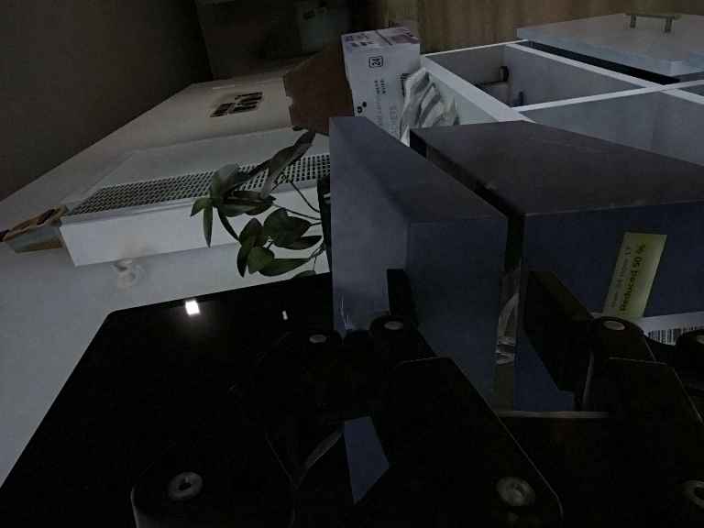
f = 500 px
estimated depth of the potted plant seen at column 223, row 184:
107.0 centimetres
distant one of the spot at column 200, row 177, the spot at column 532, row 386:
The spot at column 200, row 177
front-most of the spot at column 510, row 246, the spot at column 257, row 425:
The spot at column 257, row 425
